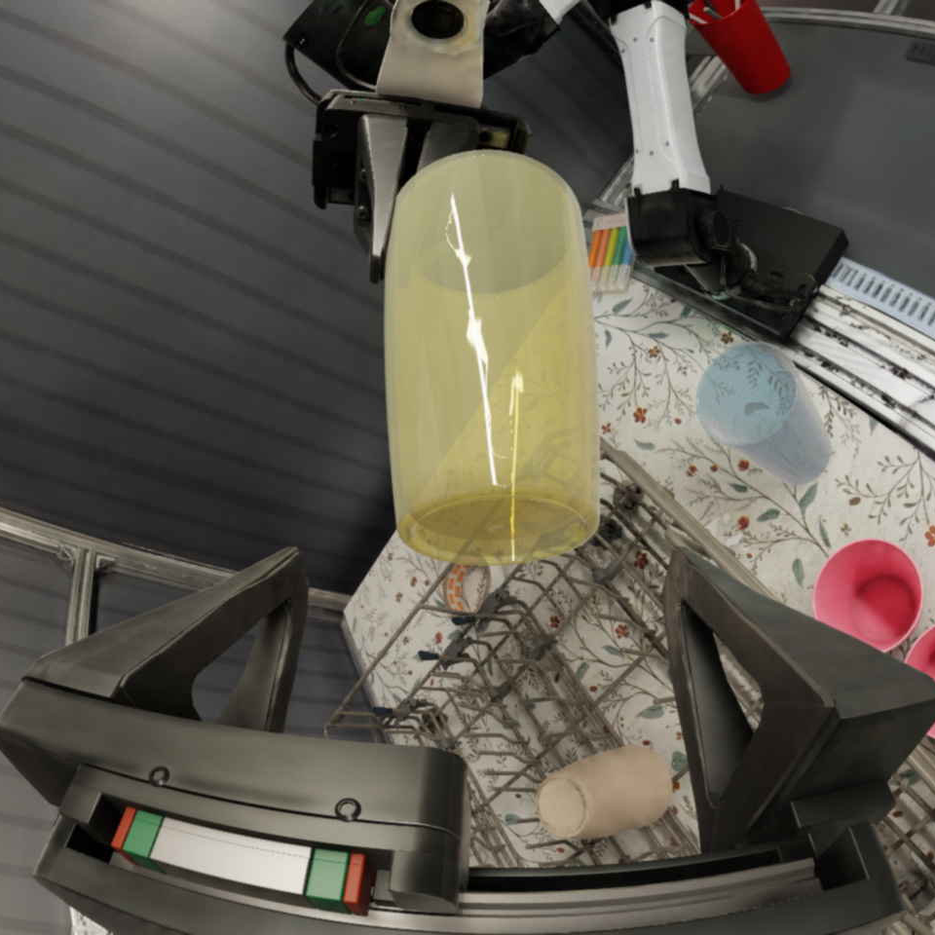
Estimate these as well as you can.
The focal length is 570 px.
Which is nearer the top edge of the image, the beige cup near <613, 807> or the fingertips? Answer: The fingertips are nearer the top of the image than the beige cup near <613, 807>.
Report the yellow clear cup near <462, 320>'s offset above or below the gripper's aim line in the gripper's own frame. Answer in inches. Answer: In gripper coordinates, the vertical correction needed to align with the yellow clear cup near <462, 320> is 2.0 inches up.
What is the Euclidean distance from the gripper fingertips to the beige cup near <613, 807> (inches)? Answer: About 13.2 inches from the beige cup near <613, 807>.
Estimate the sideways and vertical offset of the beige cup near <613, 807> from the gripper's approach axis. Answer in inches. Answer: The in-plane displacement from the gripper axis to the beige cup near <613, 807> amounts to 3.3 inches right and 12.3 inches down.
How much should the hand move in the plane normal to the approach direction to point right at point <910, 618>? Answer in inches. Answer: The in-plane displacement from the gripper axis to point <910, 618> amounts to 12.8 inches right and 7.5 inches down.
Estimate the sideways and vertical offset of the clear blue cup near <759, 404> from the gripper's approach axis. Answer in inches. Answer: Aligning the claw with the clear blue cup near <759, 404> in gripper coordinates takes 8.9 inches right and 3.4 inches down.
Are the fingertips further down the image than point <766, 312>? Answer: Yes.
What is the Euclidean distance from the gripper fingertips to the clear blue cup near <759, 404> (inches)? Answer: About 16.0 inches from the clear blue cup near <759, 404>.
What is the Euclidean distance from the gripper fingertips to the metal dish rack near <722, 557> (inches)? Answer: About 10.1 inches from the metal dish rack near <722, 557>.
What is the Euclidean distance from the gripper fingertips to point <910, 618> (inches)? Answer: About 16.0 inches from point <910, 618>.
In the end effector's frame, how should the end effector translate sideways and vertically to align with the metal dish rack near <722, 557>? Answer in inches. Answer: To center the metal dish rack near <722, 557> on the tool axis, the gripper moves 5.7 inches right and 5.1 inches down.
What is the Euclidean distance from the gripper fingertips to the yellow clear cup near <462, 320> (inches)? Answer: About 2.9 inches from the yellow clear cup near <462, 320>.
